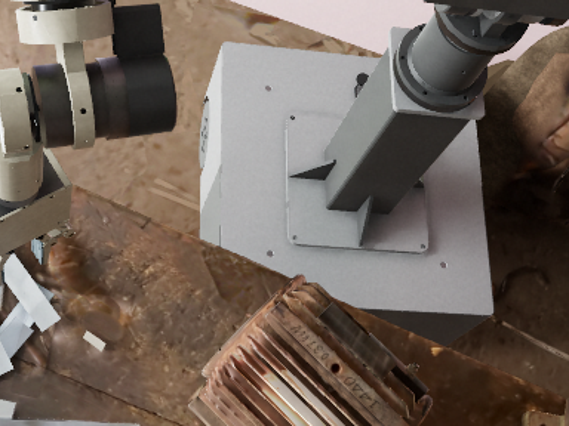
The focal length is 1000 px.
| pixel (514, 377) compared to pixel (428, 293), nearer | pixel (514, 377) |
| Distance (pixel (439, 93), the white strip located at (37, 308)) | 66.9 cm |
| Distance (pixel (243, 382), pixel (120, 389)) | 15.8 cm |
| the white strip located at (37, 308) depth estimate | 100.3 cm |
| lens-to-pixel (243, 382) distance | 90.8 cm |
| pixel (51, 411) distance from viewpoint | 97.6 cm |
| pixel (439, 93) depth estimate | 140.7 cm |
